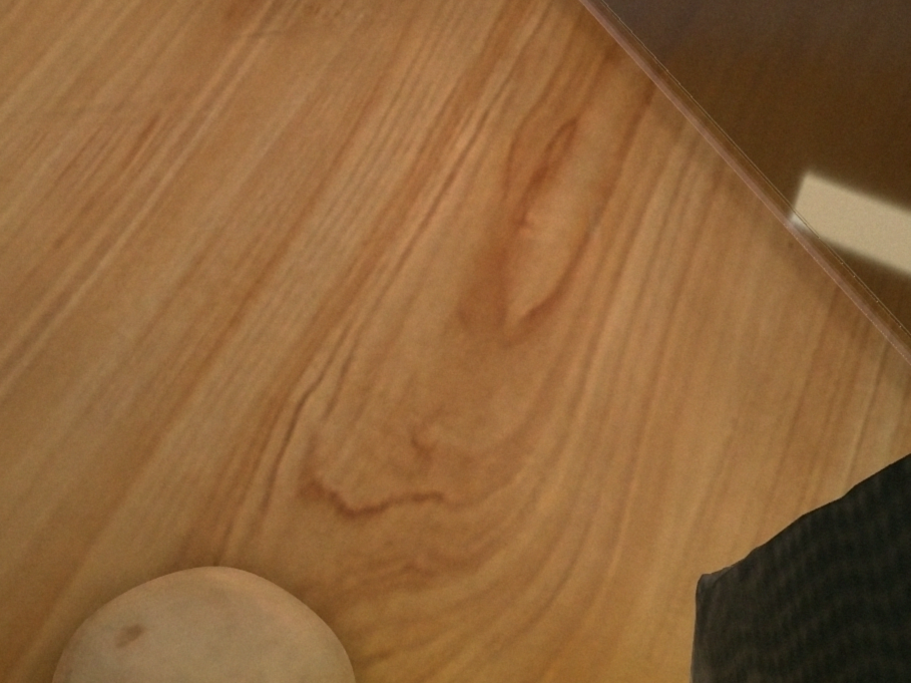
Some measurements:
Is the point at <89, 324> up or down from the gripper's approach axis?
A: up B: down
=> B
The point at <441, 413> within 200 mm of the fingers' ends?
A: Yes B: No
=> A
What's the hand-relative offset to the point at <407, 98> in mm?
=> 14 mm right, 13 mm up and 149 mm forward
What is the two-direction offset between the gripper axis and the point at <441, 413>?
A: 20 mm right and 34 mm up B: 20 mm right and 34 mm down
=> B
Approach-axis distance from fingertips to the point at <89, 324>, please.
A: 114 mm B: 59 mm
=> A
